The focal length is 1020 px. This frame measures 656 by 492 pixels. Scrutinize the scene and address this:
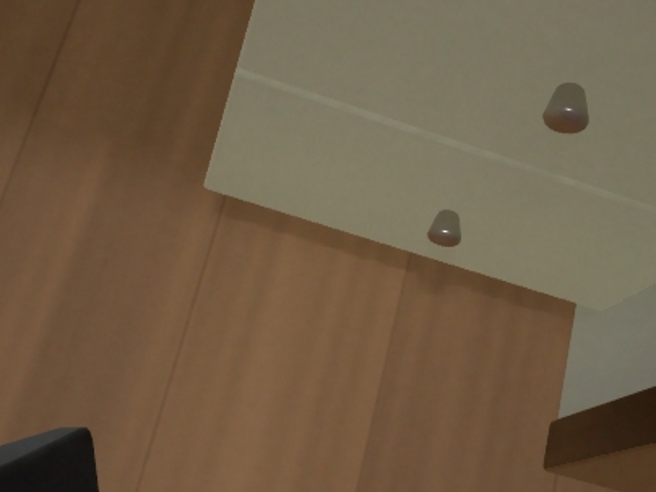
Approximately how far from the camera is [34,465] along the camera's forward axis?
7.9 centimetres

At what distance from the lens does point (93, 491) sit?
0.307 feet

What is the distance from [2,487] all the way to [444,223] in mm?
621

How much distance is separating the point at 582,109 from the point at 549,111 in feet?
0.052

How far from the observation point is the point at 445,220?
2.250 feet

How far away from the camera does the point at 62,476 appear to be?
0.279 feet

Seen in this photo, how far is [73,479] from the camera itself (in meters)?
0.088

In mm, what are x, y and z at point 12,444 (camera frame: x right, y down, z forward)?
(-25, 16, 83)

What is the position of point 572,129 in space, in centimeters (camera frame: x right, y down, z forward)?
(12.4, -5.9, 51.1)

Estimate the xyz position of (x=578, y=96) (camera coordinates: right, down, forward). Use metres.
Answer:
(0.126, -0.075, 0.505)

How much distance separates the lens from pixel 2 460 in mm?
75

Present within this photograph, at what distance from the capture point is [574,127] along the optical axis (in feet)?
1.669

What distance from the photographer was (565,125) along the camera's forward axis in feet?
1.671

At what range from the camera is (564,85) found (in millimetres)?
510
